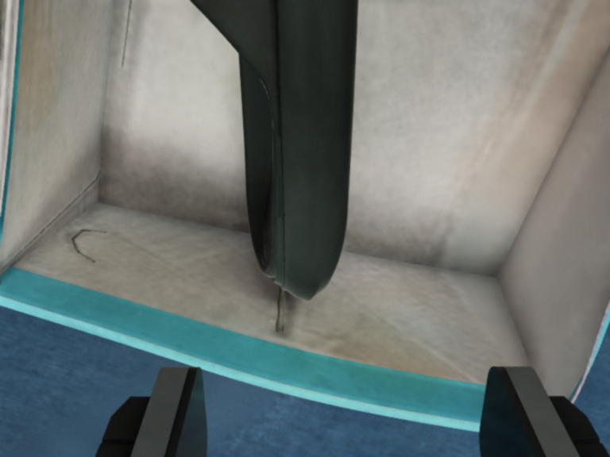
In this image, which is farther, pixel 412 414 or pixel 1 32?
pixel 412 414

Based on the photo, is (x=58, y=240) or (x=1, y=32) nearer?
(x=1, y=32)

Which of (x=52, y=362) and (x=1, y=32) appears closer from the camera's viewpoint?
(x=1, y=32)

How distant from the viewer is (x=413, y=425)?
36.4cm

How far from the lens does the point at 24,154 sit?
0.689 ft

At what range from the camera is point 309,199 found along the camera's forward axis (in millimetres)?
199

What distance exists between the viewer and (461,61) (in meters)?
0.264

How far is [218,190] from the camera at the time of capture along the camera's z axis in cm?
29.4

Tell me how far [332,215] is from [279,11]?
0.065 m

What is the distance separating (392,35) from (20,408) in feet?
0.940

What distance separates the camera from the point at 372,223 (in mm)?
299

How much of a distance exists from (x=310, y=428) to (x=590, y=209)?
0.204 m

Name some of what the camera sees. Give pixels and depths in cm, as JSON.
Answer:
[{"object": "black slipper", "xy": [312, 69], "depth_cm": 17.2}]

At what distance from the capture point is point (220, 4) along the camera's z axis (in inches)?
6.42

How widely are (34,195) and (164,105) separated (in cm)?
7.2

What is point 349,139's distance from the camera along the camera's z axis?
0.187 m

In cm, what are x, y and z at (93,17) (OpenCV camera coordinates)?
(-7.7, -7.7, 23.8)

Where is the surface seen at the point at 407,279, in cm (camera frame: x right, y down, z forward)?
(4.6, 2.3, 29.5)
